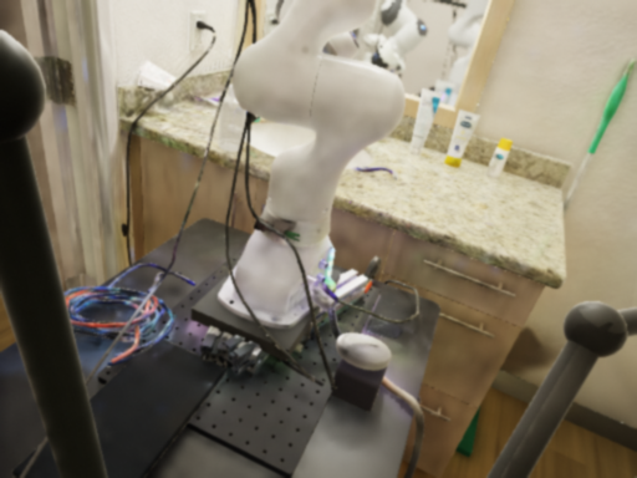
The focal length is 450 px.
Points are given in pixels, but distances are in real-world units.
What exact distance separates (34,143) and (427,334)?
51.61 inches

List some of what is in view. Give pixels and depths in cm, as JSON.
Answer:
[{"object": "black power cord", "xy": [202, 26], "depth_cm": 138.7}, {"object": "white bottle", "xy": [499, 166], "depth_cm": 131.4}, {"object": "white tube", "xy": [462, 135], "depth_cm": 132.2}]

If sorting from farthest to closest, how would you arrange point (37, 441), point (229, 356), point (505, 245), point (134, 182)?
point (134, 182), point (505, 245), point (229, 356), point (37, 441)

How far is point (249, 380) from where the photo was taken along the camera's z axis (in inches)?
27.07

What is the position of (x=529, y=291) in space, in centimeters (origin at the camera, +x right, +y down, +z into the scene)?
(46.7, 11.7, 99.2)

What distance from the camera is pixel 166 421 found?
594mm

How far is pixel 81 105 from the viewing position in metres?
1.202

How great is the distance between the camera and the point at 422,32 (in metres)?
1.352

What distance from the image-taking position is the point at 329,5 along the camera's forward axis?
588mm

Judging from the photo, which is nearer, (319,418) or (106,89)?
(319,418)

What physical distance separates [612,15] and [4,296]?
1.437 metres

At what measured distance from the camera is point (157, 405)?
2.007ft

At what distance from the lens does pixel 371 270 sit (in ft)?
3.119

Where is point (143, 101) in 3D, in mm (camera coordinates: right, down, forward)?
(-503, -396, 1289)

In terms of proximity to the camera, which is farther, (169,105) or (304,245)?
(169,105)

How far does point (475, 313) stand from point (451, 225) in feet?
0.737

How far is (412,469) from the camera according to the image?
0.746 metres

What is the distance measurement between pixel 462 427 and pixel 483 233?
57.7 centimetres
